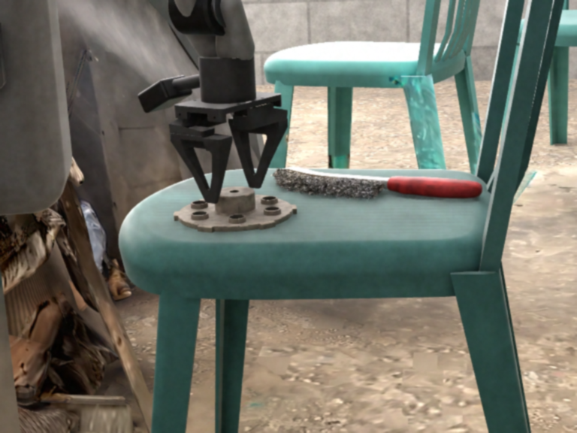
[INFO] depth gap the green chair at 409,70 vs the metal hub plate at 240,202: 1.04 m.
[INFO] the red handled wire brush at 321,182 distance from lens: 1.21 m.
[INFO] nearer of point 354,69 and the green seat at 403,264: The green seat at 403,264.
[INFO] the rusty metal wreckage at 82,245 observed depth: 1.48 m.
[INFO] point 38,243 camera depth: 1.56 m.
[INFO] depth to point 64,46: 1.97 m.
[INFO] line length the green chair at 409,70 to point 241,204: 1.12 m.
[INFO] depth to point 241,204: 1.13 m.
